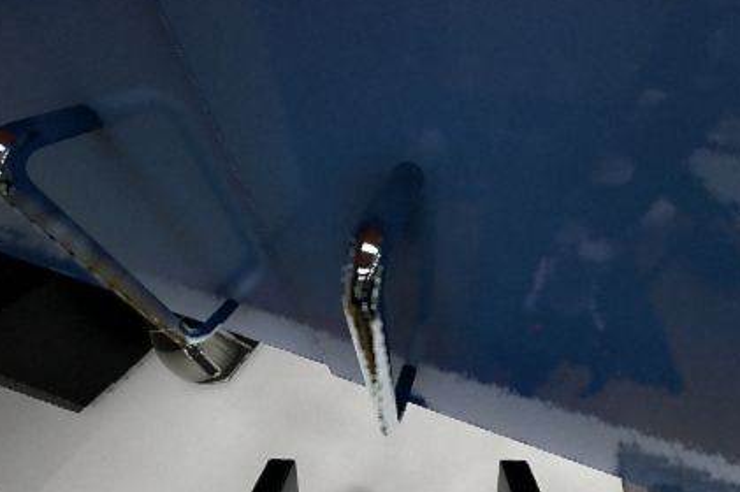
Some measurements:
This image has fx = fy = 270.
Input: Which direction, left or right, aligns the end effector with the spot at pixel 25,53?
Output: left
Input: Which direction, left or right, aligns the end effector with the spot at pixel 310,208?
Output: left
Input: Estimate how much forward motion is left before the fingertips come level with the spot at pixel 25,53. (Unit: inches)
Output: 0.8 inches
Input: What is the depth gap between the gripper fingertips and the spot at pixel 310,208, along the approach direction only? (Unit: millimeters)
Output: 12 millimeters
